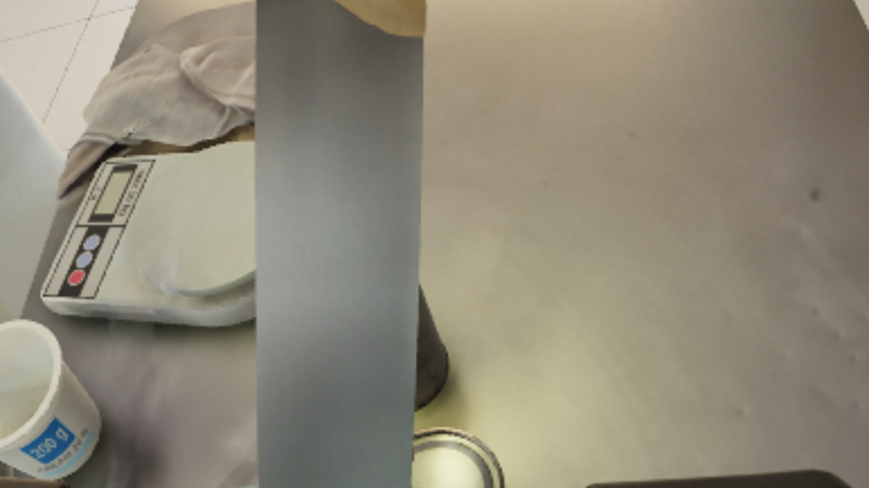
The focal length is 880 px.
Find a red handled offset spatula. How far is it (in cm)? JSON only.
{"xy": [307, 136], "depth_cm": 14.3}
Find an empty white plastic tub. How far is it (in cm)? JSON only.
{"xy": [61, 412], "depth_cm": 54.7}
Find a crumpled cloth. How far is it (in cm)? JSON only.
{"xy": [194, 77], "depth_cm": 76.8}
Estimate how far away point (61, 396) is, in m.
0.55
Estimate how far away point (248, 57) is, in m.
0.75
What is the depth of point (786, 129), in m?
0.57
